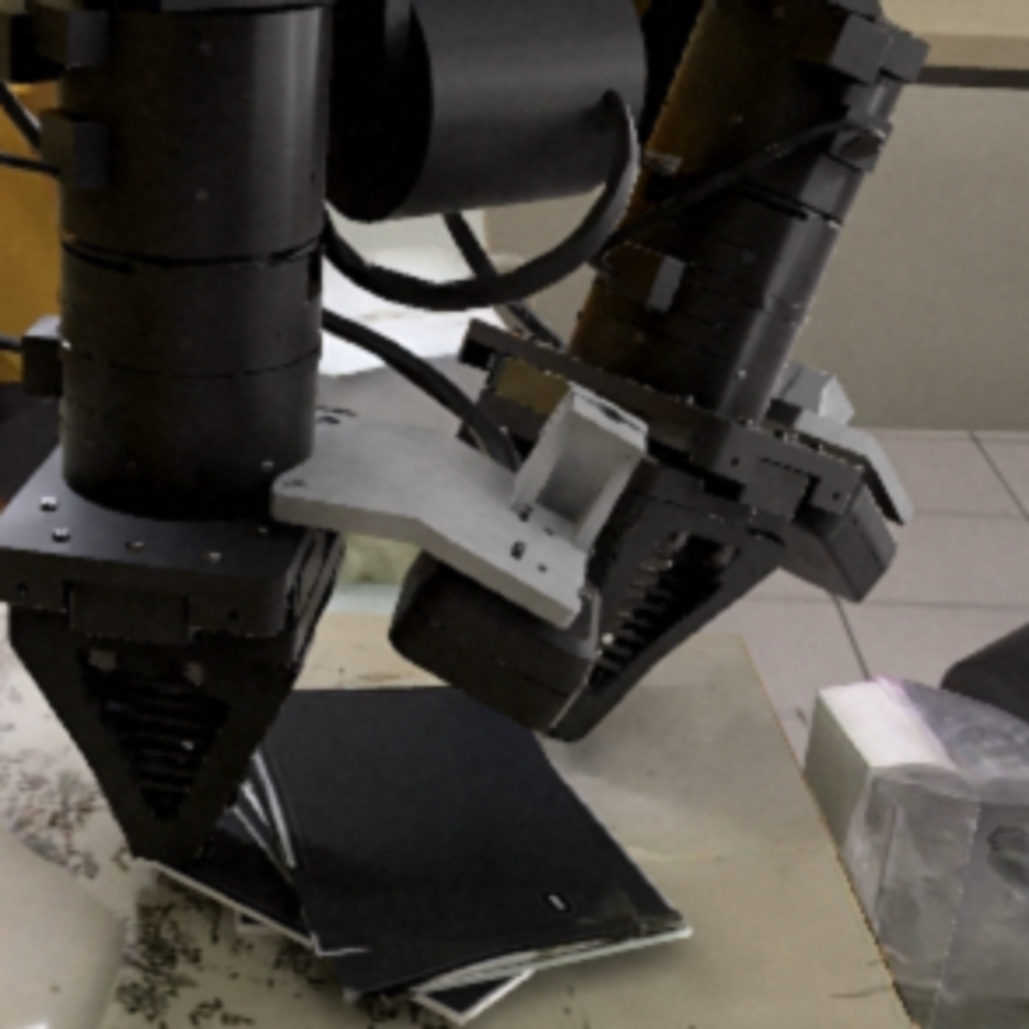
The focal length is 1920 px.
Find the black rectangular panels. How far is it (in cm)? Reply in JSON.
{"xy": [509, 845], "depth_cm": 47.3}
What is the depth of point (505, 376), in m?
0.531
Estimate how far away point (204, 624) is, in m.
0.394
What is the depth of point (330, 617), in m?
0.614
